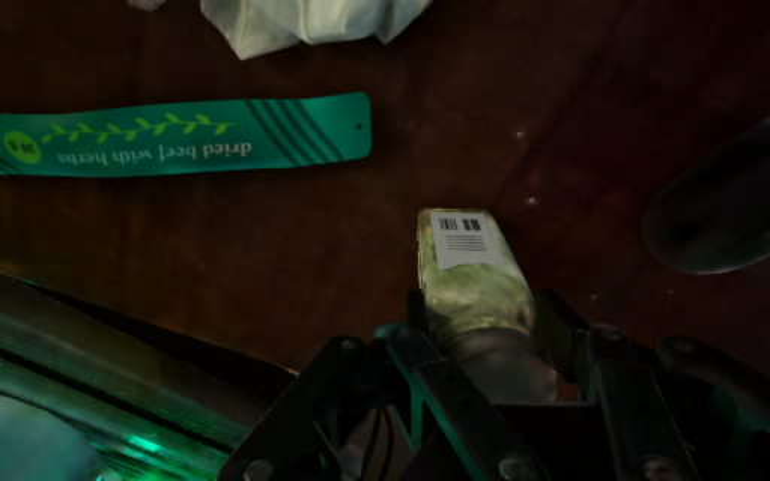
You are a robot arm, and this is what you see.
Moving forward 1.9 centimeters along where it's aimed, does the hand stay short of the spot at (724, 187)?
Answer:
Yes
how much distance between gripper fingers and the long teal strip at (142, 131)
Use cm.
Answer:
Approx. 18.7 centimeters
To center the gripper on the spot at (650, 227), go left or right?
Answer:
Right
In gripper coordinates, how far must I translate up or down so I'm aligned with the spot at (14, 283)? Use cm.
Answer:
5.2 centimeters down
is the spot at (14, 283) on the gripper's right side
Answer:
No
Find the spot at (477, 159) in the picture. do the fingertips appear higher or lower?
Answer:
Lower
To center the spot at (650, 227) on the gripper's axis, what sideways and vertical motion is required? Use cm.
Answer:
10.2 centimeters right, 2.5 centimeters up
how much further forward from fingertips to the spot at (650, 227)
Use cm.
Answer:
Approx. 4.9 centimeters
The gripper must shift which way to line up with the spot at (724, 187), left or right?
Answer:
Right
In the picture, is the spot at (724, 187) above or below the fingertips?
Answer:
Above
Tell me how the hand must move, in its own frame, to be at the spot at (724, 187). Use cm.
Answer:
12.1 centimeters right, 5.0 centimeters up, 3.1 centimeters forward
